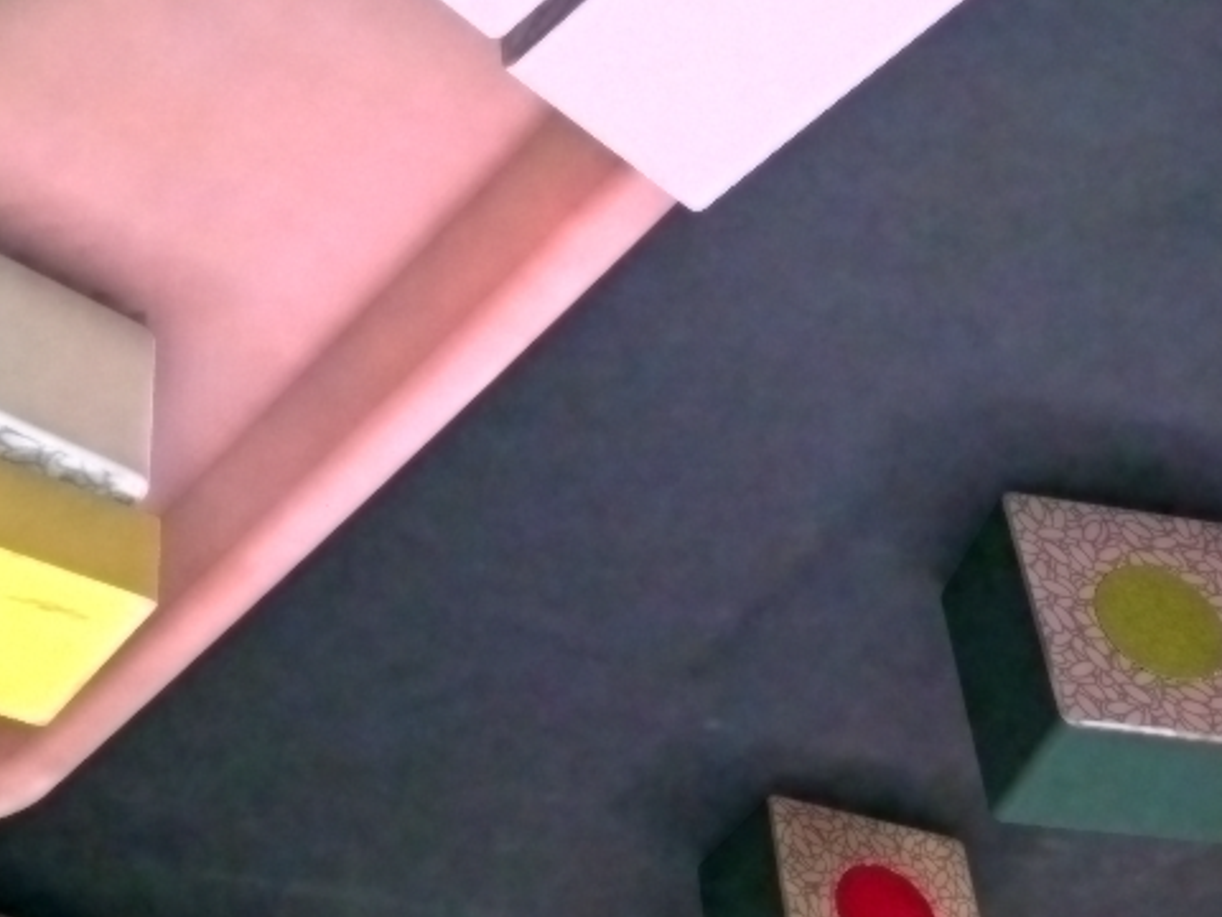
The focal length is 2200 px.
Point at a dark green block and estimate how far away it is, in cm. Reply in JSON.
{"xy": [1062, 673], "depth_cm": 26.2}
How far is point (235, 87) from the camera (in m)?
0.208
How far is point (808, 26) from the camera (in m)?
0.169
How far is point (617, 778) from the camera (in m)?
0.316
